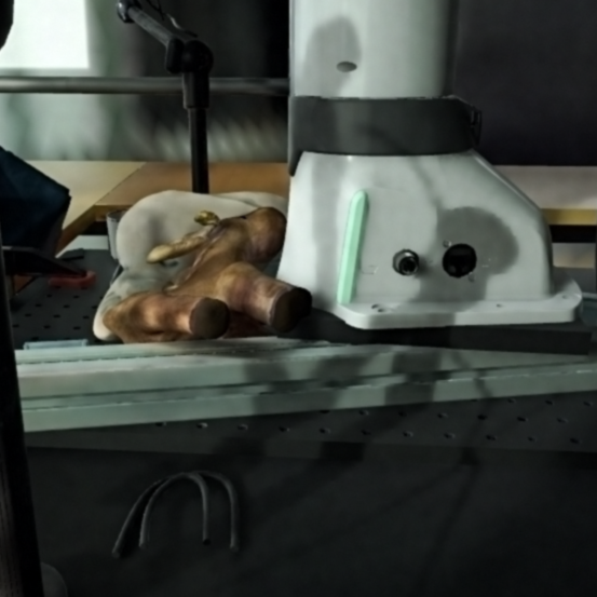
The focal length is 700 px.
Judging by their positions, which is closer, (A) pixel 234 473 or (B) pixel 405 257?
(A) pixel 234 473

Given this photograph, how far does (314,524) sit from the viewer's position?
36.7 cm

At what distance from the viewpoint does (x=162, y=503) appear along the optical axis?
14.95 inches

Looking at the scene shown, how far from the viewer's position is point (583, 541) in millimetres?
361

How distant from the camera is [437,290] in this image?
1.560ft

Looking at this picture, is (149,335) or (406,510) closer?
(406,510)

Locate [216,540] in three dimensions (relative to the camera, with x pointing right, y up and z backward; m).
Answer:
(-0.042, -0.122, -0.353)

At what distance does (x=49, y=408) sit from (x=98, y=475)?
52 millimetres

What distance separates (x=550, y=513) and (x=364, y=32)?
0.300 m

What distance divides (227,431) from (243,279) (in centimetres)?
11.9

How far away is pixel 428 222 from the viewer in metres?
0.460

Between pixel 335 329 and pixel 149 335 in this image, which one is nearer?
pixel 335 329

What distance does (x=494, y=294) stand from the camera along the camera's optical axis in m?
0.479

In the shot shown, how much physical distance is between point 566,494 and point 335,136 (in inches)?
10.13

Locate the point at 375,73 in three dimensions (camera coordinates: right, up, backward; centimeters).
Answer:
(4.8, 14.0, -44.0)

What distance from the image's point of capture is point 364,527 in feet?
1.202

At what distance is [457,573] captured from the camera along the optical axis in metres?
0.336
